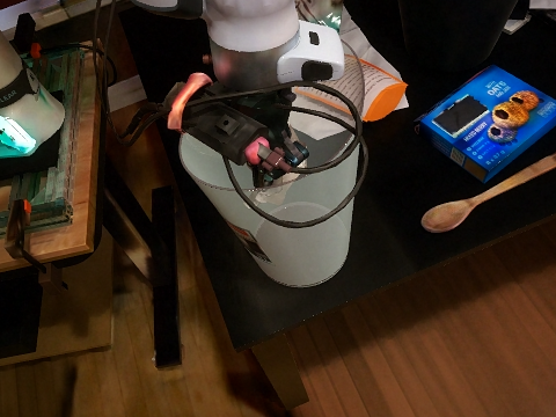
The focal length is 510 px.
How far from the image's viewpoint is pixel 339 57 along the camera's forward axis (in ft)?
1.620

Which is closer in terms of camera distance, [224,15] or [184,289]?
[224,15]

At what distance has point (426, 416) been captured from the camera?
1377 millimetres

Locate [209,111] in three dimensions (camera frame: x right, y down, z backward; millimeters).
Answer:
(-67, -94, -491)

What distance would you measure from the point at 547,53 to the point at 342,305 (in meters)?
0.651

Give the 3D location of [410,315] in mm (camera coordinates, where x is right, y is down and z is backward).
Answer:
(394, 319, -1532)

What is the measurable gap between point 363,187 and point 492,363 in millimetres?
836

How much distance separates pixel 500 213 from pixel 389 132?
24.4 centimetres

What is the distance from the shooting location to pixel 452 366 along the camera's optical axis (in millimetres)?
1438

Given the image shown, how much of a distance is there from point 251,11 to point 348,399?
4.057 feet

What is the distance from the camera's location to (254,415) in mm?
1436

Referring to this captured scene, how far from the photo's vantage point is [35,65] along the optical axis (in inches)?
46.10

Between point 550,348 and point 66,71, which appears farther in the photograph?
point 550,348

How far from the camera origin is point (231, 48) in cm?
46.1

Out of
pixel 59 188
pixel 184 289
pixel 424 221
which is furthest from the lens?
pixel 184 289

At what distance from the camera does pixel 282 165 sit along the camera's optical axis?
0.441 meters

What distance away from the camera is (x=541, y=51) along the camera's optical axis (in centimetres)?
100.9
